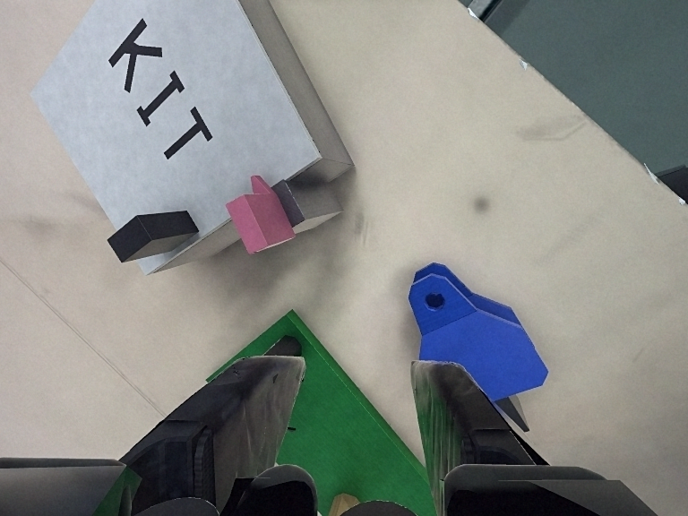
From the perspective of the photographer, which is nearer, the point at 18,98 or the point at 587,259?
the point at 587,259

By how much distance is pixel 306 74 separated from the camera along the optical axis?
15.4 cm

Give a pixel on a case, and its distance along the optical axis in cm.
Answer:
(218, 156), 13.2 cm

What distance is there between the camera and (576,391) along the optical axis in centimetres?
14.6

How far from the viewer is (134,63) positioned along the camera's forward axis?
13.5 centimetres

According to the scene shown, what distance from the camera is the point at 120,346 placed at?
28.2cm

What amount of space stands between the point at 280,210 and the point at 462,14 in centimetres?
12.7

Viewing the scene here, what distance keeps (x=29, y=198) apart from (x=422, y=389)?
1.195 ft

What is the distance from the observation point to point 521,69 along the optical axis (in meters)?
0.121

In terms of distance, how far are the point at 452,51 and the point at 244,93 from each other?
0.332 ft

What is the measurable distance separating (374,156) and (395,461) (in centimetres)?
20.8

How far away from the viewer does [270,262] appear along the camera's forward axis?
19.9 centimetres

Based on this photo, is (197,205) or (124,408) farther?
(124,408)

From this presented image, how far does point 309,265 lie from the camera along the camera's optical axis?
0.188 metres

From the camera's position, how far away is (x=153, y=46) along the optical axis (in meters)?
0.130

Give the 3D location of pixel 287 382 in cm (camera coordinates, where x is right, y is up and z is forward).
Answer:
(-1.4, -3.3, 7.4)

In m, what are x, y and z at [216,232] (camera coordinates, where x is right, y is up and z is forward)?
(-0.065, 0.013, 0.152)

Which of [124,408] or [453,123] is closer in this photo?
[453,123]
